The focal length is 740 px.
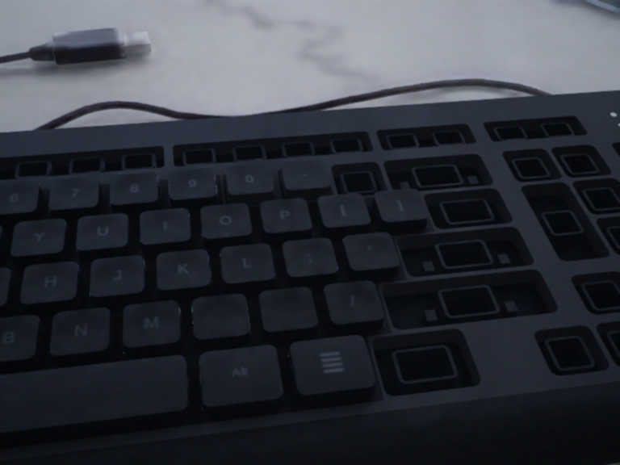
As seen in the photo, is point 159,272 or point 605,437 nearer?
point 605,437

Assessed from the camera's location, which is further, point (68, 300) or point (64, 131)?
point (64, 131)

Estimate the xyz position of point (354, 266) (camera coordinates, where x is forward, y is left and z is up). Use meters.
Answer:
(0.223, -0.014, -0.010)

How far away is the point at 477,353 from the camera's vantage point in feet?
0.680

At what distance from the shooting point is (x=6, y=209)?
0.235 m

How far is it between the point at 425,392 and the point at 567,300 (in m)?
0.057

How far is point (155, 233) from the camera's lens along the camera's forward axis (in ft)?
0.756

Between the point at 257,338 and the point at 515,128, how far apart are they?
0.463ft

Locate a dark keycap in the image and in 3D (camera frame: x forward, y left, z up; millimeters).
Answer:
[302, 173], at (254, 3, 20)

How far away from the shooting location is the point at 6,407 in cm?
18.5

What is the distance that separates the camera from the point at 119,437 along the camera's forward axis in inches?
7.27

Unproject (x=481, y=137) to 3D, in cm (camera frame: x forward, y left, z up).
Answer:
(27.8, -6.5, 3.6)

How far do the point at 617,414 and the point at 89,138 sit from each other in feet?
0.643

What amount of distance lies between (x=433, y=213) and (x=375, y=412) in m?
0.087

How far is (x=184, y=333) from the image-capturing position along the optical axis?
8.19 inches

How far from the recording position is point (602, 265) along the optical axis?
233mm

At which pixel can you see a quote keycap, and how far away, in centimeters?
(370,265), 22.4 centimeters

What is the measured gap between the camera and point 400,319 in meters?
0.223

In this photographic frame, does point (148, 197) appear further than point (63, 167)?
No
